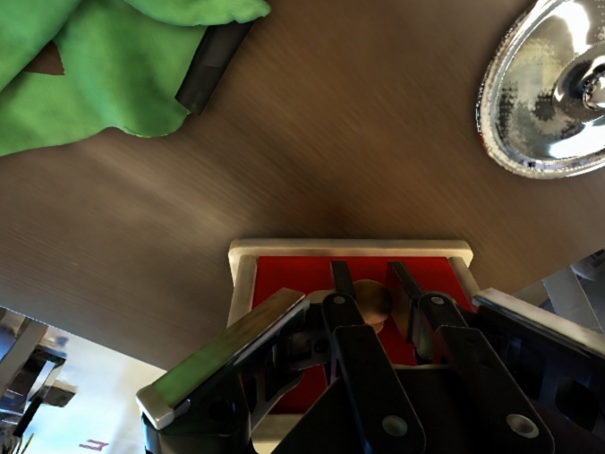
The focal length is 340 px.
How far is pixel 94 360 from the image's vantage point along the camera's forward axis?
163.9 centimetres

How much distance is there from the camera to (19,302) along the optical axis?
0.251 metres

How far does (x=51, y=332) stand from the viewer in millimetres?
1500

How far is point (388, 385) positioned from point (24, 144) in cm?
19.5

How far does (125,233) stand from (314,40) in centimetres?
15.4

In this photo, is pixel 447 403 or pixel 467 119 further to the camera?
pixel 467 119

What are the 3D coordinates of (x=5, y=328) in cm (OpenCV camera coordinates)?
(-124.2, 42.1, 148.3)

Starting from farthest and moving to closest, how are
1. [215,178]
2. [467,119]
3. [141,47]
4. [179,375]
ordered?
[215,178]
[467,119]
[141,47]
[179,375]

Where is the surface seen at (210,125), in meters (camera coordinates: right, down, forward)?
(-0.044, -0.049, 0.165)

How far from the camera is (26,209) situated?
198 mm

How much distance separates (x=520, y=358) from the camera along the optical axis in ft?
0.384

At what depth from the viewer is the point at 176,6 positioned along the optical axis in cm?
12.4

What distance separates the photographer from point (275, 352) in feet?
0.394

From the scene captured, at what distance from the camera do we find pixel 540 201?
0.630 ft

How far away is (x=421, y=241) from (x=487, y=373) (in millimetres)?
132

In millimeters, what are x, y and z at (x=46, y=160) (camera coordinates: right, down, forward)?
(-131, -34, 178)

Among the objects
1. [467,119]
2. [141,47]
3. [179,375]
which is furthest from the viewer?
[467,119]

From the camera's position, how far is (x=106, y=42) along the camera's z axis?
0.134 metres

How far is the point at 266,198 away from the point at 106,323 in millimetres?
174

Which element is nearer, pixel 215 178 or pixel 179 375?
pixel 179 375

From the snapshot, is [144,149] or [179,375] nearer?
[179,375]

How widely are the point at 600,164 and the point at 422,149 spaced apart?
92 millimetres
